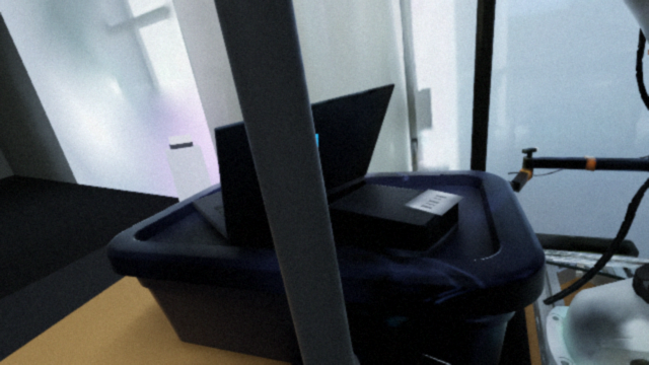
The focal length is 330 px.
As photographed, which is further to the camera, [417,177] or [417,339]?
[417,177]

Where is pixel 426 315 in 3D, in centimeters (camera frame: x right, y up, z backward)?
(12.0, -15.7, -38.9)

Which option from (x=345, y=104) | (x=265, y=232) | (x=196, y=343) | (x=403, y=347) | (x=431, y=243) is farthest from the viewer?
(x=196, y=343)

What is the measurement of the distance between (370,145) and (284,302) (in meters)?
0.321

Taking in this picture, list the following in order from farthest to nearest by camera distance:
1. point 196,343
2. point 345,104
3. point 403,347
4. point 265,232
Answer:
point 196,343, point 265,232, point 345,104, point 403,347

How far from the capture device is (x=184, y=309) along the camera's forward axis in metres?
0.567

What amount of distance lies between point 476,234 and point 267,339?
14.11 inches

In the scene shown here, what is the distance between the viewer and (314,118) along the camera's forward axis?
0.481 meters

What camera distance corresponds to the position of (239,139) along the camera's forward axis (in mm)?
423

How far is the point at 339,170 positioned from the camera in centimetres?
61.6

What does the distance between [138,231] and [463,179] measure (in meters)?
0.609

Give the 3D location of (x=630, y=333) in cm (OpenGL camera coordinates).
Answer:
(34.5, -17.0, -37.4)

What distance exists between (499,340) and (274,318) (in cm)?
30.4

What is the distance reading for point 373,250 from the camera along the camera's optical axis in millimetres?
447

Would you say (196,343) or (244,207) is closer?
(244,207)

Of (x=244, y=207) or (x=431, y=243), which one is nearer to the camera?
(x=431, y=243)

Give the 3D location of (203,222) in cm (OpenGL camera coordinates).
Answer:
(-23.5, -7.8, -64.3)

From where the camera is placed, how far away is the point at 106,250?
1.748 feet

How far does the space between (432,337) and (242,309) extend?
0.279 m

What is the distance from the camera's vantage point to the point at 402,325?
0.419 m

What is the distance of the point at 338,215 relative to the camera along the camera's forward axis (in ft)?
1.546

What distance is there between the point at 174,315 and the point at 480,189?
0.593 m

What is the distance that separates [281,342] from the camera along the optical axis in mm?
522
